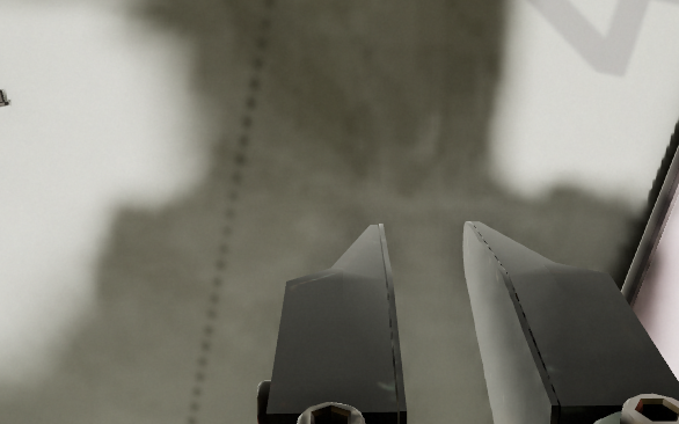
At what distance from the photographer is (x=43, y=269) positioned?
15.6cm

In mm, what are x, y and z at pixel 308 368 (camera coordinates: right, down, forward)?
(-3, 14, 81)

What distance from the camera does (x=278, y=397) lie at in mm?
77

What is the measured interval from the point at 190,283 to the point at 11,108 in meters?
0.042

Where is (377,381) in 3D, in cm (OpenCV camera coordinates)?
(0.3, 1.5, 7.9)

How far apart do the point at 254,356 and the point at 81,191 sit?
4.2 centimetres

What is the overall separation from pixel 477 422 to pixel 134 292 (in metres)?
0.067

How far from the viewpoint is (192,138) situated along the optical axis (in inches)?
5.76

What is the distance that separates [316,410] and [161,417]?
10.6 cm

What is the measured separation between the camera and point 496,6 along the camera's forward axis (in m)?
0.137

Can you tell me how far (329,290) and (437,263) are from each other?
0.196 ft

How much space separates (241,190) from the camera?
0.490 ft

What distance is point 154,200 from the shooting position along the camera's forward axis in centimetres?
15.0

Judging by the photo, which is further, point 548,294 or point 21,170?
point 21,170

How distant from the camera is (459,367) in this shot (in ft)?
0.528

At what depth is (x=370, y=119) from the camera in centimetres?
14.4

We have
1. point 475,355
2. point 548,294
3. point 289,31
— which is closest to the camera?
point 548,294

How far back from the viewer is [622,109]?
14.3 cm

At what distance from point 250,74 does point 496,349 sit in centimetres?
6.3

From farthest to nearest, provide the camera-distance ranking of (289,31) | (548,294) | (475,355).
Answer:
(475,355)
(289,31)
(548,294)

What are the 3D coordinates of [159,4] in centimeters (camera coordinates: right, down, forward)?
(-2.8, -3.3, 13.8)
